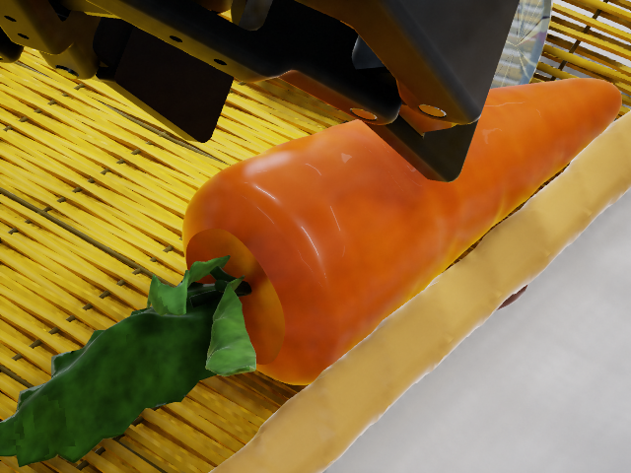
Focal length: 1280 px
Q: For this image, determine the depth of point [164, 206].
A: ~34.9 centimeters
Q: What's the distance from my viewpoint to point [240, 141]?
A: ~36.9 centimeters
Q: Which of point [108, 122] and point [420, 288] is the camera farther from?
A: point [108, 122]
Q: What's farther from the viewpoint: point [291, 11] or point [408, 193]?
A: point [408, 193]
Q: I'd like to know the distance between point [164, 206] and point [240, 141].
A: ~3.4 centimeters
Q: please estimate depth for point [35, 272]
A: ~32.9 centimeters
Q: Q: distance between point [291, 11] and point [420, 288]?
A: ~9.4 centimeters
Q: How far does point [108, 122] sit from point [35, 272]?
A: ~6.5 centimeters
